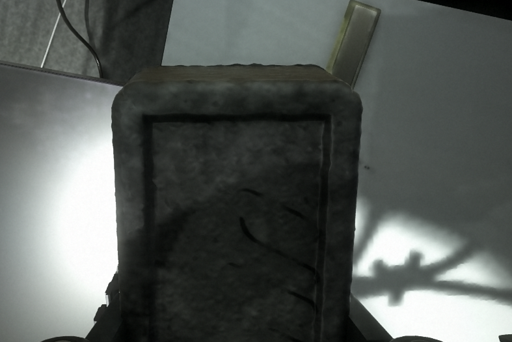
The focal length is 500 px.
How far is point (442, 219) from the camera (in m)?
0.216
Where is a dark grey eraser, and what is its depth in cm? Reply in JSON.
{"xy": [274, 254], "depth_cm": 10.7}
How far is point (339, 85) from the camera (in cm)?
9.9
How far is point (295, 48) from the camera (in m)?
0.205
